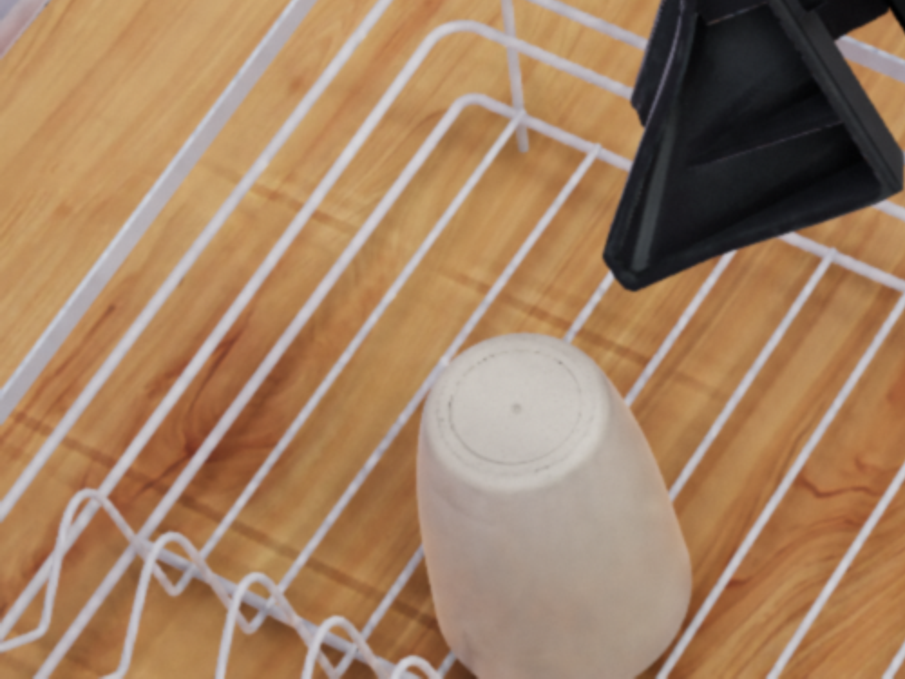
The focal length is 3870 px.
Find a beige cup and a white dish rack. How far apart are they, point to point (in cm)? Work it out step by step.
Beige cup: at (540, 558), depth ~ 109.5 cm
White dish rack: at (24, 600), depth ~ 116.7 cm
Gap across the image ~ 15.7 cm
Depth gap = 116.7 - 109.5 = 7.2 cm
Straight-line distance = sqrt(gap across the image**2 + depth gap**2) = sqrt(15.7**2 + 7.2**2) = 17.3 cm
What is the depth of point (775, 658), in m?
1.187
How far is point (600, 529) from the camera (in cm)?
109.6
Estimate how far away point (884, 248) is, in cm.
125.7
